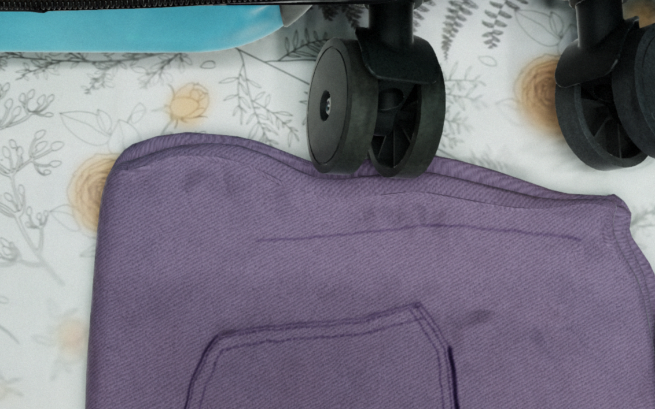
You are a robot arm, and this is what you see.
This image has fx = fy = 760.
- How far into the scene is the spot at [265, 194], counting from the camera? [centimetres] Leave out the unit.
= 34.6
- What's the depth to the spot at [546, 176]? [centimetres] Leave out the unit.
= 35.9
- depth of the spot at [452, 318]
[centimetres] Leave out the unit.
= 34.5
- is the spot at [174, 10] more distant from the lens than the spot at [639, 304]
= no
